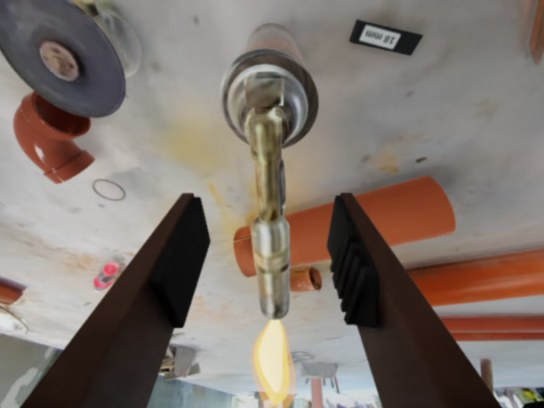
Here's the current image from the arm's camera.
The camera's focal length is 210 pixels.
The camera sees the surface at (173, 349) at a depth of 142.4 cm.
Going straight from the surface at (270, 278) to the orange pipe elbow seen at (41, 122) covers 33.9 cm.
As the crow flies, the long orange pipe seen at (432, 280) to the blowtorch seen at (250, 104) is 72.4 cm.
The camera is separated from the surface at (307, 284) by 64.0 cm.
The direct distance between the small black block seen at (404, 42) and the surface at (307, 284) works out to 58.9 cm.
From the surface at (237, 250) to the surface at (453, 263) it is 61.8 cm.
